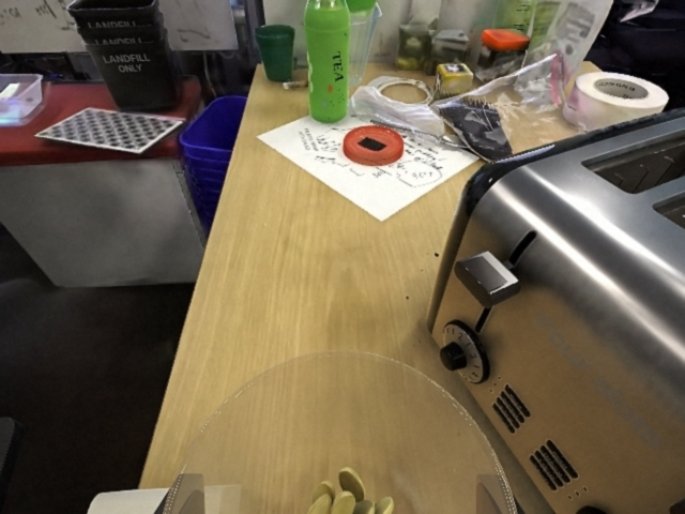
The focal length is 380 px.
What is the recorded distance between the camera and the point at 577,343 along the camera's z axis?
0.199m

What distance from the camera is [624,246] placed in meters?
0.189

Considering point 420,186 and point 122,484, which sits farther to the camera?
point 122,484

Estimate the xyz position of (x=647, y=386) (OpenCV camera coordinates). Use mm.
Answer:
(136, 58, 171)

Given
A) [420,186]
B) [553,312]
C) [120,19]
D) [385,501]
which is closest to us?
[385,501]

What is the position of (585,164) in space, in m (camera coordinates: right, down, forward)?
(0.155, -0.059, 0.244)

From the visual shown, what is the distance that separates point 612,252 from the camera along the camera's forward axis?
189mm

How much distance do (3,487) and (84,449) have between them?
2.843ft

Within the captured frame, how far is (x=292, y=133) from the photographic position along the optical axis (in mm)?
628

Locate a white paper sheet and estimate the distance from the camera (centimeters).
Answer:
(315,142), 60.7 centimeters

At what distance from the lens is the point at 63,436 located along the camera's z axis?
3.322ft

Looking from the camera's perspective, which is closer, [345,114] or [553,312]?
[553,312]

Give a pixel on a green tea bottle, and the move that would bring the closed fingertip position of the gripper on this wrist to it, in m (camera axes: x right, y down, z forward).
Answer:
(319, 24), offset (-0.032, -0.400, 0.415)

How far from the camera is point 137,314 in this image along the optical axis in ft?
4.197

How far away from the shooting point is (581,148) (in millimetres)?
250

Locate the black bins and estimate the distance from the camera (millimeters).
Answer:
[136,26], 920 millimeters

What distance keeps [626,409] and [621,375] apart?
18 millimetres

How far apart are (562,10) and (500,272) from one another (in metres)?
0.630

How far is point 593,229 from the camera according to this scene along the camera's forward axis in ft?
0.653

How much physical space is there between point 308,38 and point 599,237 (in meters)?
0.514
